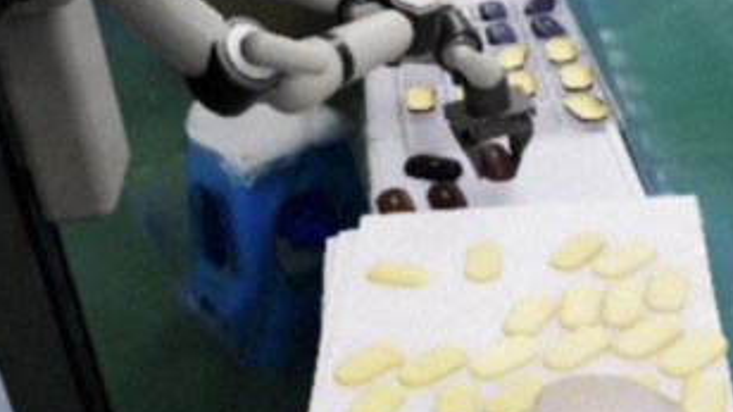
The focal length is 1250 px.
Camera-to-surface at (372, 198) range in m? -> 1.71
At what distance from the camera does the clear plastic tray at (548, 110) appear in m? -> 1.86
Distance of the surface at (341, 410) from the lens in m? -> 1.29
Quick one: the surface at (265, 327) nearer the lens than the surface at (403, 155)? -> nope
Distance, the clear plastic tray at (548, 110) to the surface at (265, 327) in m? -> 1.01
